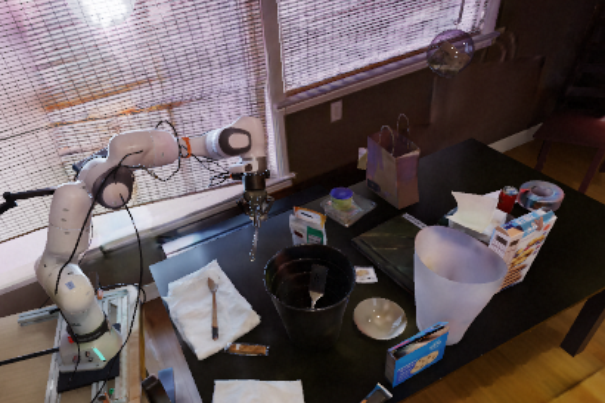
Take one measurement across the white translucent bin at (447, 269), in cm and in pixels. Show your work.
Actual span ≈ 33.7 cm
Edge pixels: (417, 327), (472, 237)
Span in pixels = √((472 - 417)² + (327 - 237)²) = 105 px
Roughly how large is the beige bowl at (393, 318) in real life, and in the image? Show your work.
Actual span ≈ 15.8 cm
Edge pixels: (363, 301), (398, 336)
Span in pixels = √((398 - 363)² + (336 - 301)²) = 49 px
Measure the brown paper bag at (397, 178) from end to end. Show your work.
Actual span ≈ 35.2 cm
Edge pixels: (375, 133), (411, 205)
Span in pixels = √((411 - 375)² + (205 - 133)²) = 80 px
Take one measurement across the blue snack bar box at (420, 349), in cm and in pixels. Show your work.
Actual span ≈ 21.0 cm
Edge pixels: (385, 371), (448, 334)
Span in pixels = √((448 - 385)² + (371 - 334)²) = 73 px
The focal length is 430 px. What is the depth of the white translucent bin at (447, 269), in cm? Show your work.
Distance from the camera = focal length × actual span / span in pixels = 430 × 33.7 / 105 = 138.0 cm
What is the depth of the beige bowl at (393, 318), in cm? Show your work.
Distance from the camera = focal length × actual span / span in pixels = 430 × 15.8 / 49 = 138.7 cm
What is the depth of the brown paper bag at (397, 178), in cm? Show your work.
Distance from the camera = focal length × actual span / span in pixels = 430 × 35.2 / 80 = 189.2 cm
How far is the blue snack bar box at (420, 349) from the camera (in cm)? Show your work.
Distance from the camera = focal length × actual span / span in pixels = 430 × 21.0 / 73 = 123.7 cm
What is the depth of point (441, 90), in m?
2.73
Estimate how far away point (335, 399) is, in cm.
126.3
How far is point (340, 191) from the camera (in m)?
1.81
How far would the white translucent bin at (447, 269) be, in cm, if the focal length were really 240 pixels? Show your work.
Distance from the camera = focal length × actual span / span in pixels = 240 × 33.7 / 105 = 77.0 cm
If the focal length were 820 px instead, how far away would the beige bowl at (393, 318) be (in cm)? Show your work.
Distance from the camera = focal length × actual span / span in pixels = 820 × 15.8 / 49 = 264.4 cm
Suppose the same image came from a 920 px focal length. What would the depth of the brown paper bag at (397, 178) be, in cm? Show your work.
Distance from the camera = focal length × actual span / span in pixels = 920 × 35.2 / 80 = 404.8 cm
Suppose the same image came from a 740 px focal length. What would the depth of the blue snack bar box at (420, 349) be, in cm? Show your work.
Distance from the camera = focal length × actual span / span in pixels = 740 × 21.0 / 73 = 212.9 cm
